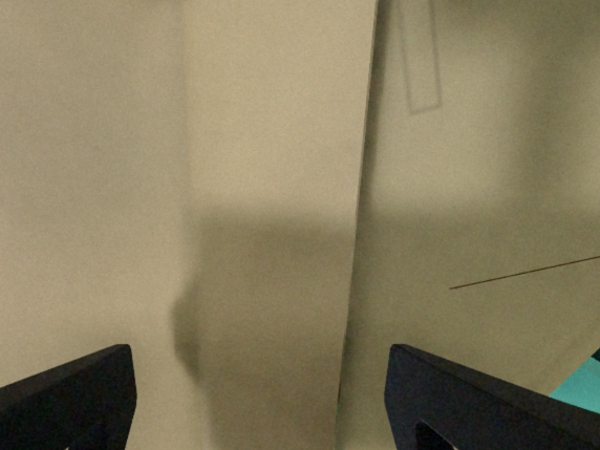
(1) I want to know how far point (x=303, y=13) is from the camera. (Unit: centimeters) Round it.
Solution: 6
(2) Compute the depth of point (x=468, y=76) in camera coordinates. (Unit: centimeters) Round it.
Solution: 8
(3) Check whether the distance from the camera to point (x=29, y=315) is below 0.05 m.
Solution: No
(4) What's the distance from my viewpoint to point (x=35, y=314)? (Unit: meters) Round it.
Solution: 0.08
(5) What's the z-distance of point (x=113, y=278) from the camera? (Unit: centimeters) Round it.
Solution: 8
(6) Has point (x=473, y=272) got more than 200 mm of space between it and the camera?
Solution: No
